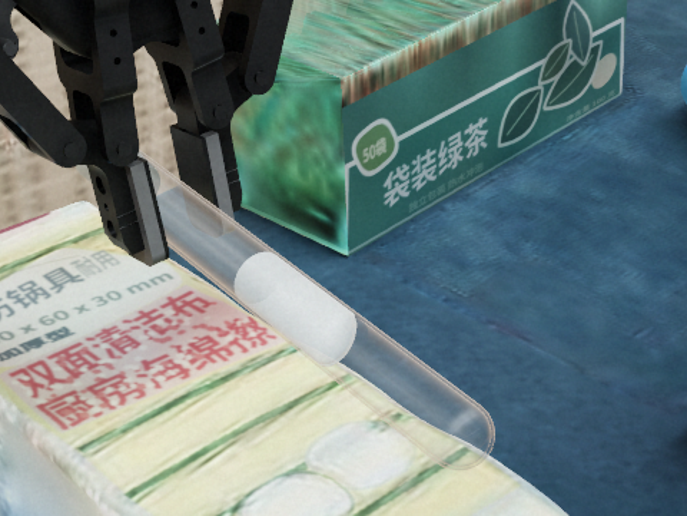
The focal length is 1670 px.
- Could you estimate how far the spot at pixel (115, 447) is from the camera?
- 566 mm
- Depth of the spot at pixel (378, 437) from the viewer?
- 568 mm
- Need depth of the clear test tube seen at (232, 264) from the camera.
- 529 mm
- I'd like the distance from the camera to the spot at pixel (656, 2).
- 1098 mm
- Need depth of the spot at pixel (483, 248) from the camera.
- 822 mm
- which is nearer, the spot at pixel (6, 169) or the spot at pixel (123, 128)
- the spot at pixel (123, 128)
